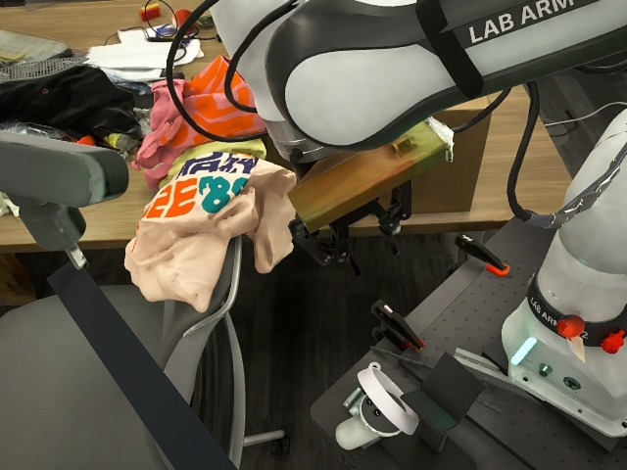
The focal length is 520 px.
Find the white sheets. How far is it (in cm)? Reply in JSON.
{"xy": [150, 57], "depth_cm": 155.6}
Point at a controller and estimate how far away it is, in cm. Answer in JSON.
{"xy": [385, 412], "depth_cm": 63.3}
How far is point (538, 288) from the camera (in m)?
0.70
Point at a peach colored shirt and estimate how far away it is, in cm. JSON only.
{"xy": [198, 213], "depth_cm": 60.7}
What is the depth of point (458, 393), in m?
0.65
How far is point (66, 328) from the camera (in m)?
1.15
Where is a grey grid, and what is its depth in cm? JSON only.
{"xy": [81, 58], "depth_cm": 143.4}
